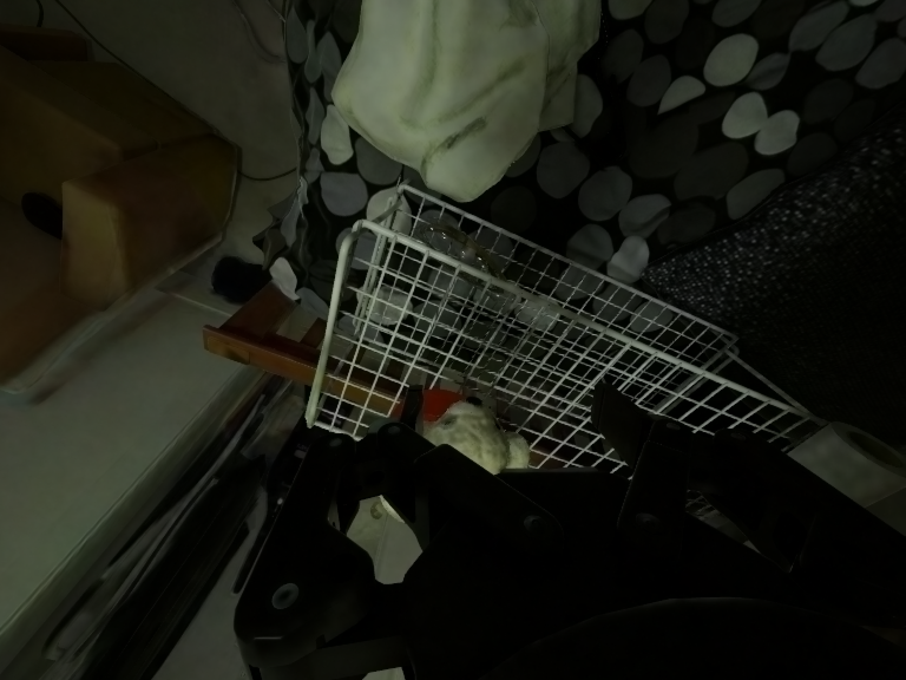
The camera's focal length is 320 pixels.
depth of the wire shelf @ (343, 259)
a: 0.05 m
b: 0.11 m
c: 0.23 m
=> c
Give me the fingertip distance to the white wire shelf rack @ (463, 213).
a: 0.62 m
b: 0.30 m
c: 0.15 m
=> b
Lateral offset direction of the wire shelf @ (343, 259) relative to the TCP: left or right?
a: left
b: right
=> a
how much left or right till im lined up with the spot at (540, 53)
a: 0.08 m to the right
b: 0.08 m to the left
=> a
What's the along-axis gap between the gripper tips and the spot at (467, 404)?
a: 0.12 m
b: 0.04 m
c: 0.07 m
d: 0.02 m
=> c
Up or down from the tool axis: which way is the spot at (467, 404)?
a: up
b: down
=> b
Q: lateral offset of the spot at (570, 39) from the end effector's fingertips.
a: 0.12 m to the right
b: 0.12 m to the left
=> a
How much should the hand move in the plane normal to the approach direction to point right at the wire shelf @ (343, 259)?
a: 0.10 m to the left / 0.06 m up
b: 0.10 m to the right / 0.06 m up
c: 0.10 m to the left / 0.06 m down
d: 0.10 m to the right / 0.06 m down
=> a
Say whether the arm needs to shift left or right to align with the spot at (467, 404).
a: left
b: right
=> a
